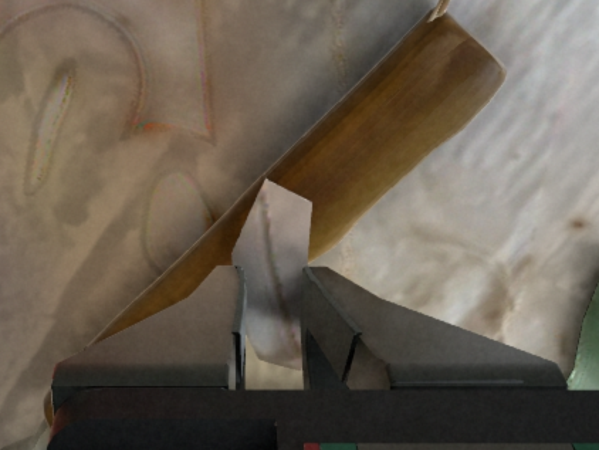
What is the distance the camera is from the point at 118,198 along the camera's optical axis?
0.822ft

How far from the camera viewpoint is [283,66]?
0.24 meters

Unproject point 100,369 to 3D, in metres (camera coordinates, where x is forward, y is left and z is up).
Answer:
(0.112, 0.023, -0.017)

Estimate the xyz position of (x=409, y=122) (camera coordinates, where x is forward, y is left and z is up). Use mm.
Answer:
(221, -25, 23)

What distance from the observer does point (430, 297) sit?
27.2cm

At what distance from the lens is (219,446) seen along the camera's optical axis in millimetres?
107

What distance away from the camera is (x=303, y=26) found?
232 mm

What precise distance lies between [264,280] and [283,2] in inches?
2.96

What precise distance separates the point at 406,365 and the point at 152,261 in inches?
6.07

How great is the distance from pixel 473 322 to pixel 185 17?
118 mm

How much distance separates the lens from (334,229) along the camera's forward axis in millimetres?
235

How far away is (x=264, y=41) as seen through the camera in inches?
9.18

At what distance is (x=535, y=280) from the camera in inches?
10.70

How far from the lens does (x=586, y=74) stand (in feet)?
0.80

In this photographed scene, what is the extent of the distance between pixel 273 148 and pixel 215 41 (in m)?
0.03

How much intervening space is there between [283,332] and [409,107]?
0.06m

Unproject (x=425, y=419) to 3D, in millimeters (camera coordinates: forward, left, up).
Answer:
(107, -13, -21)
